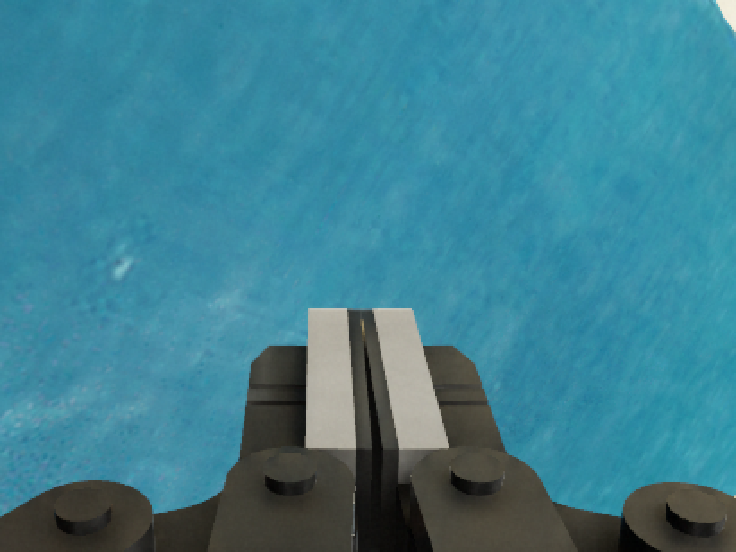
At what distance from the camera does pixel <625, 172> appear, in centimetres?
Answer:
54.5
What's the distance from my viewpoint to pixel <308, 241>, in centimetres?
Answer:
40.4
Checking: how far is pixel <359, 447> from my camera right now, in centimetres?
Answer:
10.7
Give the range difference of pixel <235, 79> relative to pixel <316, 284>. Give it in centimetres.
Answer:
-7.9
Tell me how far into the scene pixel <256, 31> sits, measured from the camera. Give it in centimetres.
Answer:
33.7
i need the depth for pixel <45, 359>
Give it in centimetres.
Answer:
34.3
